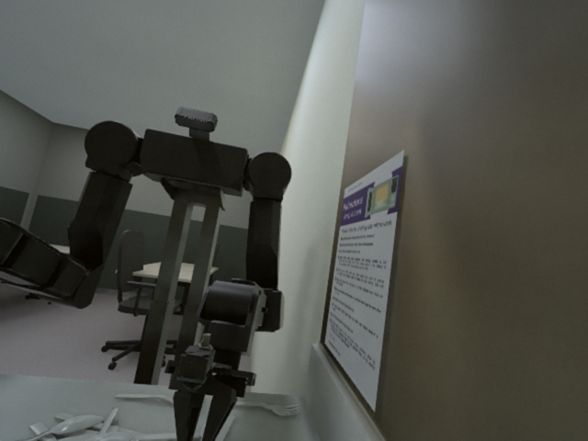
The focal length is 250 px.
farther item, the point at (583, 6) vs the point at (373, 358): The point at (373, 358).
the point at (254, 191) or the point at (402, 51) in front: The point at (402, 51).
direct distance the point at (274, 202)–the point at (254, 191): 59 mm.
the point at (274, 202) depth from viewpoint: 683 mm.
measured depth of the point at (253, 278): 686 mm.
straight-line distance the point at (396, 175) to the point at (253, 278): 491 mm.
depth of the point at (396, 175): 310 mm.
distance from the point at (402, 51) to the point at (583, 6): 244 mm.
